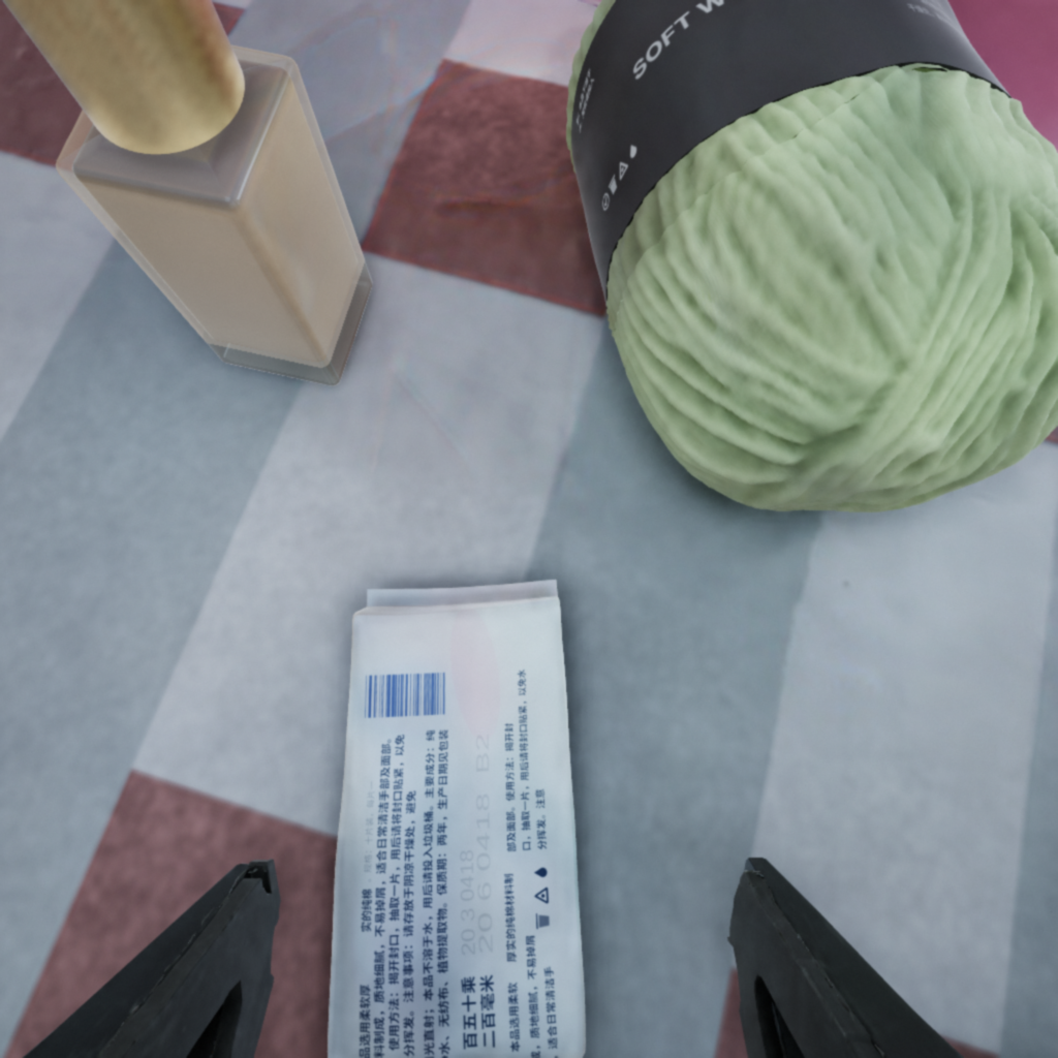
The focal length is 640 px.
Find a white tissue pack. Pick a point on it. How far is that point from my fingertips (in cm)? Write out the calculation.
Where the fingertips would meet: pixel (502, 894), depth ≈ 9.5 cm
White tissue pack: pixel (473, 864), depth ≈ 11.4 cm
Ahead = object depth − fingertip depth = 11.4 − 9.5 = 1.9 cm
Right of the fingertips ≈ -0.6 cm
Down from the fingertips ≈ 0.6 cm
Straight-line distance = √(ahead² + right² + down²) = √(1.9² + (-0.6)² + 0.6²) = 2.1 cm
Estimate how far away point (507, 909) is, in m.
0.11
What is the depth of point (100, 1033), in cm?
6.2
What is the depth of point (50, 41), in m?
0.08
